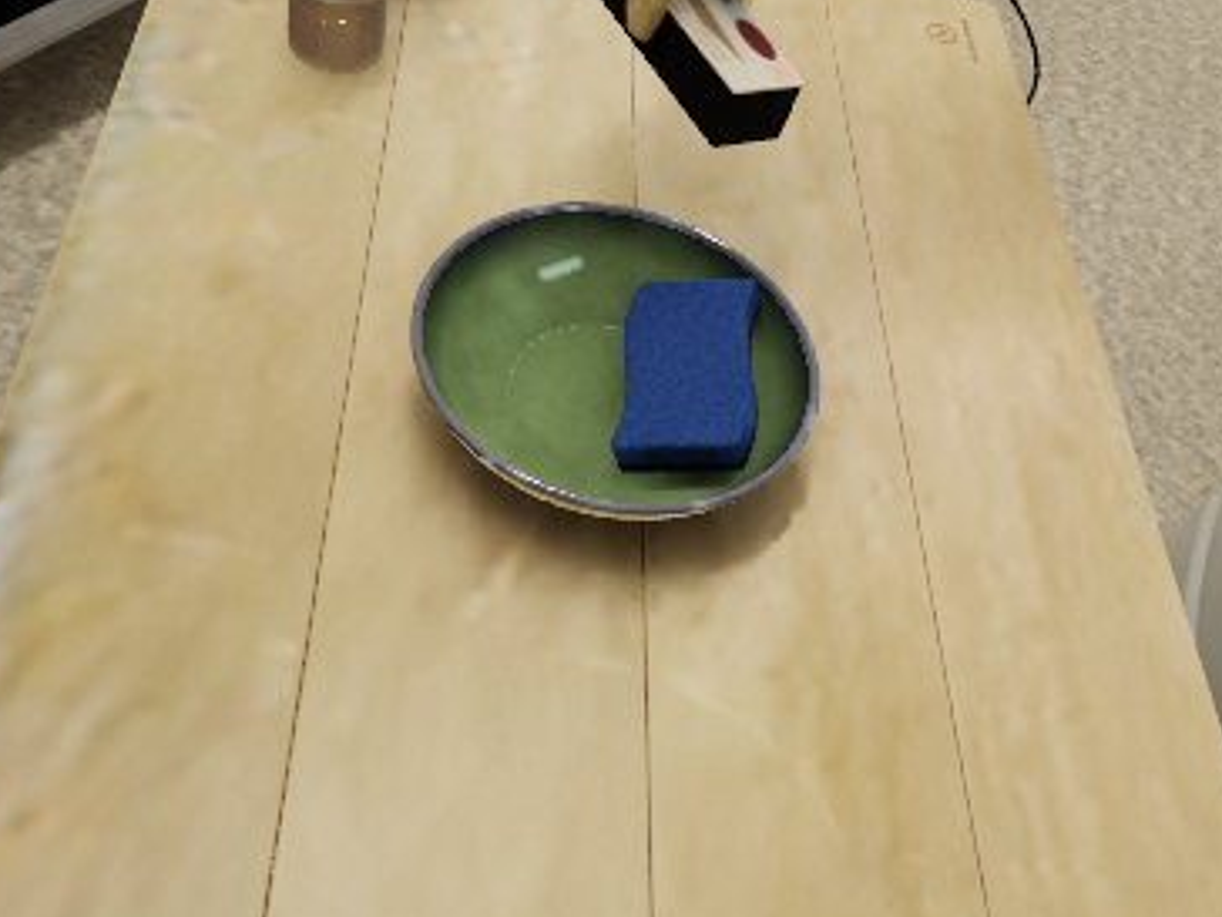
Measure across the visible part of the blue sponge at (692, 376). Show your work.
True size ≈ 6.7 cm
Edge pixels: (624, 374), (751, 378)
Size in pixels = √((751 - 624)² + (378 - 374)²) = 127 px
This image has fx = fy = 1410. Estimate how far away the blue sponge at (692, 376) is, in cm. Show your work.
Distance = focal length × true size / size in pixels = 1410 × 6.7 / 127 = 74.4 cm
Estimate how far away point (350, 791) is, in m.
0.579
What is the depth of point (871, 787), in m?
0.645
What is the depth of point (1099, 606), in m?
0.753
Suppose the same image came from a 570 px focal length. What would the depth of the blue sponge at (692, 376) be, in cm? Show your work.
Distance = focal length × true size / size in pixels = 570 × 6.7 / 127 = 30.1 cm
